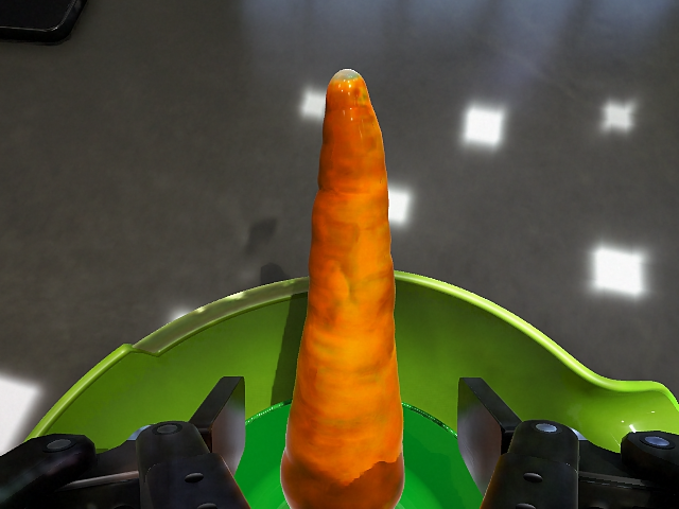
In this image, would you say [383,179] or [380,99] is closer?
[383,179]

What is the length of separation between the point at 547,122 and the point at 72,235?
11.03 inches

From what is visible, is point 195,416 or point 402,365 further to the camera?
point 402,365

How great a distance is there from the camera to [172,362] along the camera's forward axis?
165mm

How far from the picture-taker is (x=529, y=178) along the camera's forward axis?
0.935 feet

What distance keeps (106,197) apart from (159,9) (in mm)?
157

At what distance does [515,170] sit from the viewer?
0.943ft

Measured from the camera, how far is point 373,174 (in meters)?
0.125

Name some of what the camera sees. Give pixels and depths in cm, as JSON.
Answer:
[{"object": "carrot", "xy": [338, 458], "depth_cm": 13.8}]

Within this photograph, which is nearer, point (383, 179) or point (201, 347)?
point (383, 179)

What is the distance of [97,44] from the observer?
0.328m

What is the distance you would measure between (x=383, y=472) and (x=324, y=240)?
0.068 m

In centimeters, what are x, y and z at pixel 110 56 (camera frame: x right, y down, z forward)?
(-14.8, -12.8, 32.3)

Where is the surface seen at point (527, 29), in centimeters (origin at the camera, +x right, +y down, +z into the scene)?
(13.0, -15.6, 34.4)

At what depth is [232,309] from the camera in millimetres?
162

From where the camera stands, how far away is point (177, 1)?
349mm

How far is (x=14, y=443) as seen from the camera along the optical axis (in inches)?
8.43

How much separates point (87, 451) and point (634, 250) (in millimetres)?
270
